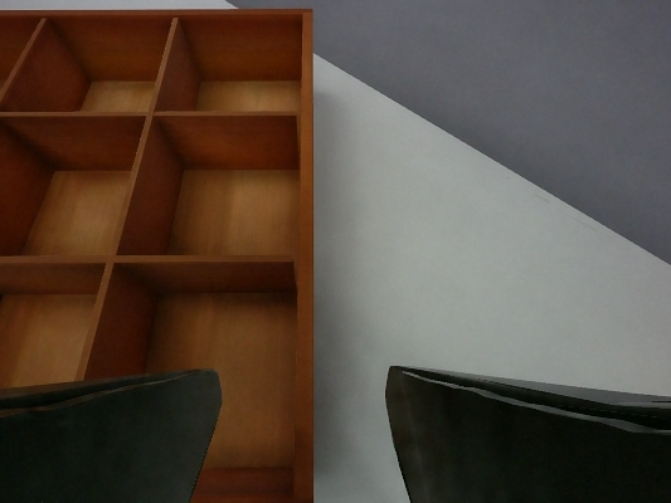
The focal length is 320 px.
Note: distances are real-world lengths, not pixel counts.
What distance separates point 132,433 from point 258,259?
9.3 cm

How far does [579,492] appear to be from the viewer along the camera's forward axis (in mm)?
28

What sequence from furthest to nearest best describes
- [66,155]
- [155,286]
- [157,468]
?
[66,155] → [155,286] → [157,468]

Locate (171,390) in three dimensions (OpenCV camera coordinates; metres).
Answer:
(-0.029, 0.024, 0.055)

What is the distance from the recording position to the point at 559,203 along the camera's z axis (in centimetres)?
22.6

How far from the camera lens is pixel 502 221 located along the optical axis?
0.711 feet

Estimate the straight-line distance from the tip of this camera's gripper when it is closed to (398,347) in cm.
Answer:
10.8

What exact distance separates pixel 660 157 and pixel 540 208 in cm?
5.9

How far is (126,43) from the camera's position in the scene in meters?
0.208

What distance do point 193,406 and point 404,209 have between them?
0.179m

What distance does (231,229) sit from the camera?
188 mm

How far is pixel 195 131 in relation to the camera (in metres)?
0.174

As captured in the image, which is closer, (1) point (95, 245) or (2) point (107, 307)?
(2) point (107, 307)

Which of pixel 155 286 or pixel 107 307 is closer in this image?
pixel 107 307

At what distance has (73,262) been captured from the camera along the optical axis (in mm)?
128

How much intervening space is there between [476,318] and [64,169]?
269 millimetres

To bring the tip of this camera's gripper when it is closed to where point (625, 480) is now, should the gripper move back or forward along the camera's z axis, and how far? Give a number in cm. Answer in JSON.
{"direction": "back", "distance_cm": 5.8}

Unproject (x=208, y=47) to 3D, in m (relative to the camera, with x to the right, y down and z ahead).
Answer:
(-0.087, -0.140, 0.214)

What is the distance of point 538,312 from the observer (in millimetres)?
193

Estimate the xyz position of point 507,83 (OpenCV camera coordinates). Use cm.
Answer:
(10.7, -10.6, 21.1)

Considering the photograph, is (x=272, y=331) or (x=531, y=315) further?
(x=531, y=315)

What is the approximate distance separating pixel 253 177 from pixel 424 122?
0.137 metres

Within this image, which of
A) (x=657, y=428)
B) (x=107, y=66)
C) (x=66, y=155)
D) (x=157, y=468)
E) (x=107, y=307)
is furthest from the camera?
(x=107, y=66)

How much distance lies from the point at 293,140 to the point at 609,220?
0.220 meters

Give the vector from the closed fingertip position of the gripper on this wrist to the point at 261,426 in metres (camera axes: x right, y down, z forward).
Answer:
(-0.026, 0.054, 0.065)

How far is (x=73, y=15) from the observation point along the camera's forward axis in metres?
0.191

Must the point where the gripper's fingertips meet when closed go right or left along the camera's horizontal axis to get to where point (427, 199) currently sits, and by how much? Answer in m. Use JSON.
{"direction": "right", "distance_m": 0.069}
